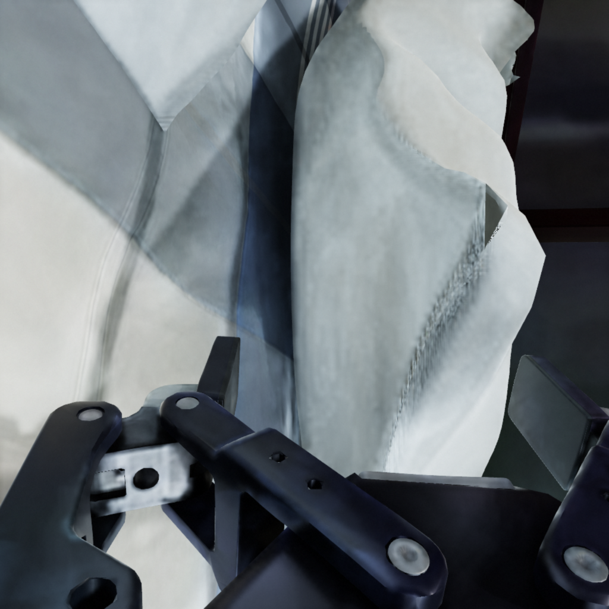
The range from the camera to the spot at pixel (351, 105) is 22 cm.
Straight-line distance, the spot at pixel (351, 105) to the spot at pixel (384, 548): 19 cm.
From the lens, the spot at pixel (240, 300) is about 25 cm away.
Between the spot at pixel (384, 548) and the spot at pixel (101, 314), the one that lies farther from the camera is the spot at pixel (101, 314).
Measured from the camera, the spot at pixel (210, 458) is 9 cm away.
